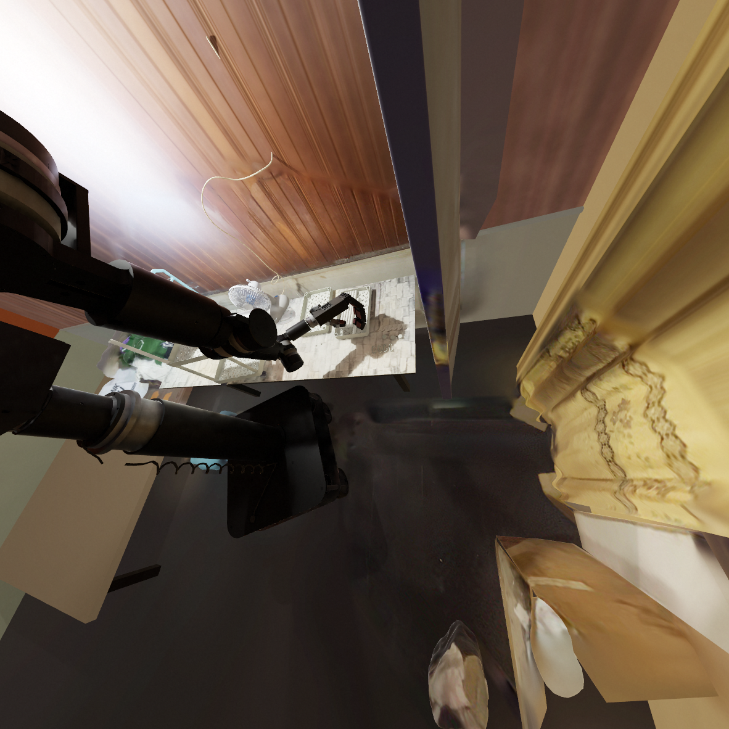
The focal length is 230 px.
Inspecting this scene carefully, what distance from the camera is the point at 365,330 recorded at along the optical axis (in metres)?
0.988

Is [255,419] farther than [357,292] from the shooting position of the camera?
Yes

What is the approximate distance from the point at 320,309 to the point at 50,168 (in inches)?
25.26

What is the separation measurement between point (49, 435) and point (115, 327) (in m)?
0.467

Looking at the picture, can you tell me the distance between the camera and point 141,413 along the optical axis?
0.644m

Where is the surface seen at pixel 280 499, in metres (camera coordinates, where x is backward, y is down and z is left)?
(-1.063, 0.604, 0.432)

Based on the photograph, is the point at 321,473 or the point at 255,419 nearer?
the point at 321,473

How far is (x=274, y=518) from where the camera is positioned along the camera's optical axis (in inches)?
40.88

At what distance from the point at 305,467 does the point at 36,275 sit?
1.013 meters

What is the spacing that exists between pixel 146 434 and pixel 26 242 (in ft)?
2.000

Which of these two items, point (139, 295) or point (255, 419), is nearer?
point (139, 295)

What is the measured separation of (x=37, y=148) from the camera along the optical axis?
0.269 m

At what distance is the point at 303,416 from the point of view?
1196mm

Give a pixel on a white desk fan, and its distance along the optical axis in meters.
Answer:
(245, 299), 1.047 meters

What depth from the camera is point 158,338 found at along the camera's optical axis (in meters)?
0.393

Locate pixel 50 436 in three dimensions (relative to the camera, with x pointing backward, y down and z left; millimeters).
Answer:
(-528, 167, 762)

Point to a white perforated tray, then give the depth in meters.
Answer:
[338, 330], 1.053 meters

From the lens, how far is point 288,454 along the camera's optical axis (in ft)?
3.735

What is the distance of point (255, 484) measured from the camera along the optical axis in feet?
3.706
